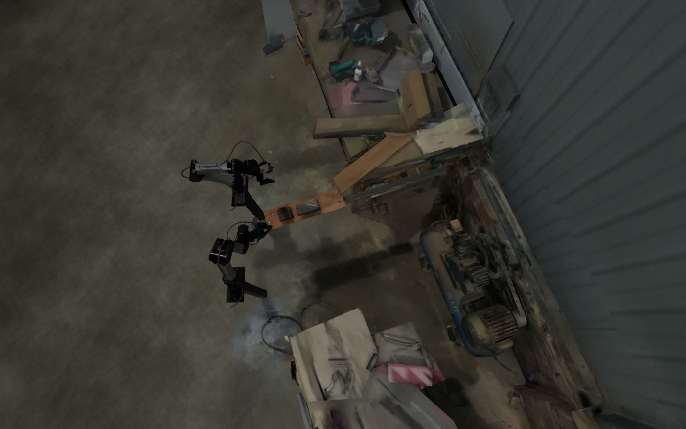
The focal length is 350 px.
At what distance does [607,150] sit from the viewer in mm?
1514

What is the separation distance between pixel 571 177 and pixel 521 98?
511 millimetres

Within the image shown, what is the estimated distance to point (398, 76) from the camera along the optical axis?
2460 mm

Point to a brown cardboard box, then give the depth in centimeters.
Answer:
(419, 91), 217.9 centimeters

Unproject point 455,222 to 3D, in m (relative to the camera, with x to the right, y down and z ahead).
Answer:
(0.751, 0.057, 2.386)

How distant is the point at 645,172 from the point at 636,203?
13.9 cm

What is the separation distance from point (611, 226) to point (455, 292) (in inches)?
41.72

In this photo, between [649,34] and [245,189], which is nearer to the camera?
[649,34]

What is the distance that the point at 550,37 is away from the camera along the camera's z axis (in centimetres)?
162.5

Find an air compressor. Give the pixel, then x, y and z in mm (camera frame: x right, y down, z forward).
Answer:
[463,286], at (725, 438, 2150)

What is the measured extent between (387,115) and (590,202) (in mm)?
1232

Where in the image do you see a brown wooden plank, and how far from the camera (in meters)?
(334, 201), 2.200 meters

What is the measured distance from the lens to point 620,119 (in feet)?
4.627

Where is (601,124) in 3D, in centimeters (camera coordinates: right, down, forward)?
(107.3, -37.2, 150.4)

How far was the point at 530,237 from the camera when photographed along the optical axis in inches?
88.63

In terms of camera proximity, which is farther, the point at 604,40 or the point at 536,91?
the point at 536,91

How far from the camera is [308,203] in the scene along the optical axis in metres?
2.147

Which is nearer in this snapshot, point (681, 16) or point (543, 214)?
point (681, 16)

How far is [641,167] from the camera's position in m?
1.389

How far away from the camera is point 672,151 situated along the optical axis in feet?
4.127

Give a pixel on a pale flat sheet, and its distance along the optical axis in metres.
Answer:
[434, 141], 2.301 metres
